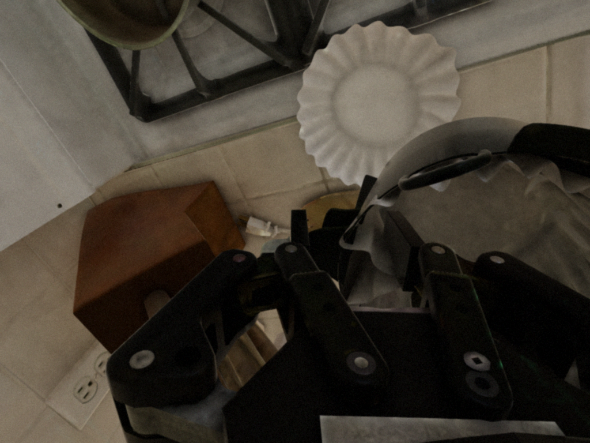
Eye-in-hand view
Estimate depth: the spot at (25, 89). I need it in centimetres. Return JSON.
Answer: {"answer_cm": 37}
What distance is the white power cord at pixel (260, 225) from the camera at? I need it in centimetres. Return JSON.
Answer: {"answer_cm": 46}
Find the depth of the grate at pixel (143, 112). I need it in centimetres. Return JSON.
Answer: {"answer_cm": 42}
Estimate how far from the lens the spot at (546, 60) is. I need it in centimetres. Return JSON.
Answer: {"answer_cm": 30}
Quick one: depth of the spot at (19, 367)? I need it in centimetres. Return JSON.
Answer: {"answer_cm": 41}
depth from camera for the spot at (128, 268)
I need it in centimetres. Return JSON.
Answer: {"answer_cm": 30}
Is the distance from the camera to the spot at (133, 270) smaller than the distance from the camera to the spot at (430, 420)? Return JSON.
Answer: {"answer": false}
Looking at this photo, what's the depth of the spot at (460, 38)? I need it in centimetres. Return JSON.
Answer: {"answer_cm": 31}
